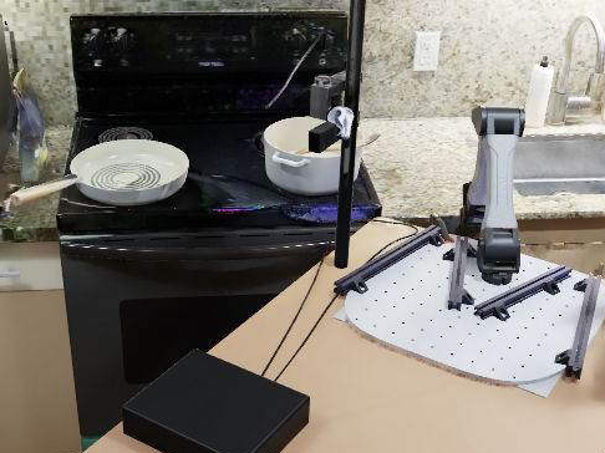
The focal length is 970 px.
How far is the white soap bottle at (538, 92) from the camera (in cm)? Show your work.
Actual span ≈ 18.8 cm
Opposite edges: (532, 129), (543, 67)
Span in pixels = √((543 − 532)² + (129 − 67)²) = 63 px
Depth = focal length × actual span ÷ span in pixels = 970 × 18.8 ÷ 63 = 289.5 cm
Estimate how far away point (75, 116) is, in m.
2.701
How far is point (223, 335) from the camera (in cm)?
242.6
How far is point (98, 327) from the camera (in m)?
2.375
